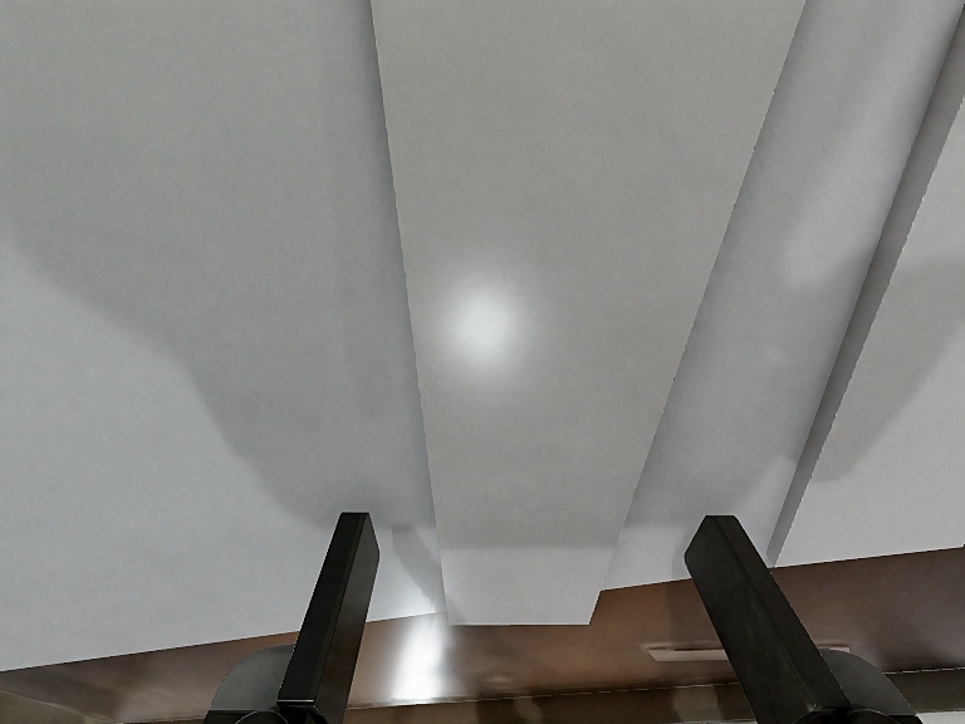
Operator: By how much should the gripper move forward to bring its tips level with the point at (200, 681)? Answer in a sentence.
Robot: Depth-wise, along the approach, the point at (200, 681) lies in front of the fingers by 0.9cm.
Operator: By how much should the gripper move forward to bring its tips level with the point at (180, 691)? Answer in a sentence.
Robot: Depth-wise, along the approach, the point at (180, 691) lies in front of the fingers by 1.0cm.
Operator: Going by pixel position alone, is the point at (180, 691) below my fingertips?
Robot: Yes.
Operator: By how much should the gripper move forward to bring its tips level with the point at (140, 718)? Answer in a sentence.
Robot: Depth-wise, along the approach, the point at (140, 718) lies in front of the fingers by 1.2cm.
